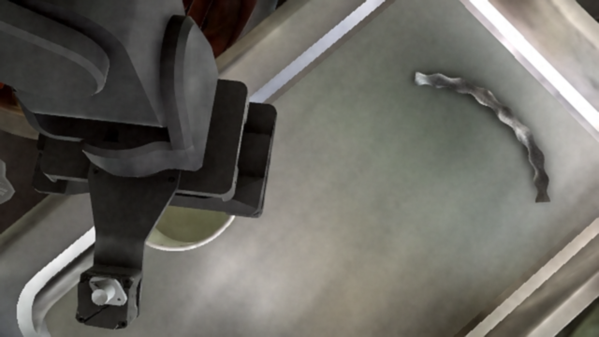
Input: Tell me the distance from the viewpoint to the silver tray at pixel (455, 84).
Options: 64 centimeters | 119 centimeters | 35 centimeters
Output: 64 centimeters
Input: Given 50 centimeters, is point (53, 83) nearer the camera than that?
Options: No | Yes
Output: Yes
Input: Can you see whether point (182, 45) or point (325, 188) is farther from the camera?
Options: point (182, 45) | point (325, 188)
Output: point (325, 188)
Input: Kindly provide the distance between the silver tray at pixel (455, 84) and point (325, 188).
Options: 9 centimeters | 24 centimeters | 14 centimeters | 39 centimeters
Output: 14 centimeters
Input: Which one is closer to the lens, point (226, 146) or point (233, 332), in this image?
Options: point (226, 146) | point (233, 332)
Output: point (226, 146)
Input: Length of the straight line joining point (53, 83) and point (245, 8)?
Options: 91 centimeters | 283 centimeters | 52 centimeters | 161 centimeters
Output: 52 centimeters
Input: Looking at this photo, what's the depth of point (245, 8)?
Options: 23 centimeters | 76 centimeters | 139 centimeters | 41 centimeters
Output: 76 centimeters
